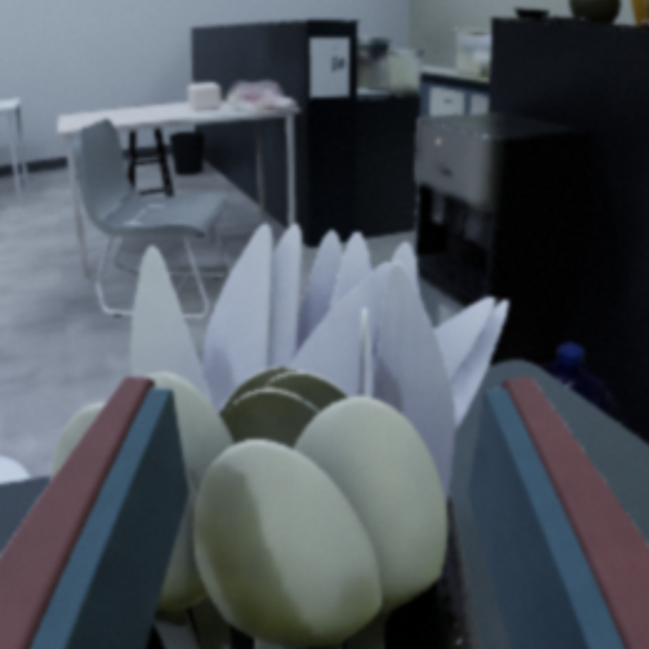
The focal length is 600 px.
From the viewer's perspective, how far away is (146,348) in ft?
0.490

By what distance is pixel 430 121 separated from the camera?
1322 mm

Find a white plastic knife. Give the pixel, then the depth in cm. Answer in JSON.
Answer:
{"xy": [283, 318], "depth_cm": 16.7}

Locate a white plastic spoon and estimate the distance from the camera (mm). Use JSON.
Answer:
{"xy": [318, 550], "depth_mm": 97}

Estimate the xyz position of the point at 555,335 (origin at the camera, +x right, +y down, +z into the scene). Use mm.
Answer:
(604, 41, 1488)

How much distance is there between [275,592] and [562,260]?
142.5 centimetres

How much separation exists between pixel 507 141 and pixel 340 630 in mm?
1193

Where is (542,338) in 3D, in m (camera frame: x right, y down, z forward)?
(0.561, 0.046, 1.468)

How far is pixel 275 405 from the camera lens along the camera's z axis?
0.114 m

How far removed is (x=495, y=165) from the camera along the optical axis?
1168 mm

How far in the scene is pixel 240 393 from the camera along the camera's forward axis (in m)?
0.124

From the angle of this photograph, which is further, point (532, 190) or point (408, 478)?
point (532, 190)

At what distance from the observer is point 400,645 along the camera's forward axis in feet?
0.557

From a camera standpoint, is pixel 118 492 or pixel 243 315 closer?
pixel 118 492

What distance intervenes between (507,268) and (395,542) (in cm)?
127.5

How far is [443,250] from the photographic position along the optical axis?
1.581 meters

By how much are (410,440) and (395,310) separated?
30mm

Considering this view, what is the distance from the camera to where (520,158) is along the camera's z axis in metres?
1.184

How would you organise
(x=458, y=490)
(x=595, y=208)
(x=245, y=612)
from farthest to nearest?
(x=595, y=208)
(x=458, y=490)
(x=245, y=612)
